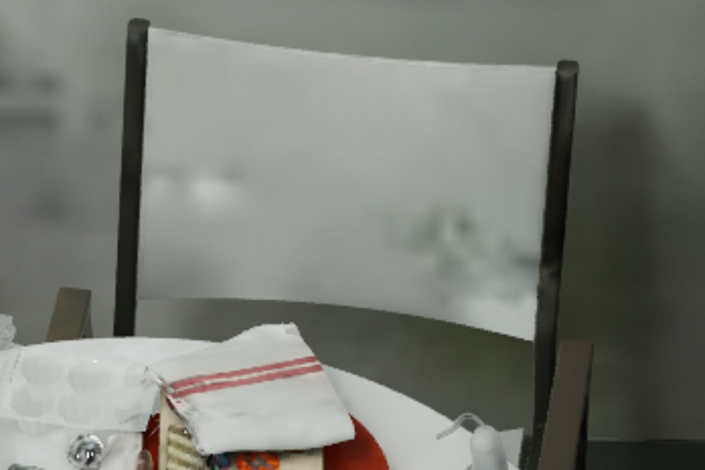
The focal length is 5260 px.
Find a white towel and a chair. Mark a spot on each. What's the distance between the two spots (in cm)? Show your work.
White towel: at (270, 383), depth ≈ 483.9 cm
Chair: at (379, 201), depth ≈ 528.4 cm
Difference across the image ≈ 22.2 cm
Depth difference = 528.4 − 483.9 = 44.5 cm
Straight-line distance = √(difference across the image² + depth difference²) = √(22.2² + 44.5²) = 49.7 cm
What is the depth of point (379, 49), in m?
5.365
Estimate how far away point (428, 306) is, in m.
5.344
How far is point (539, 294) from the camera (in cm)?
529.3
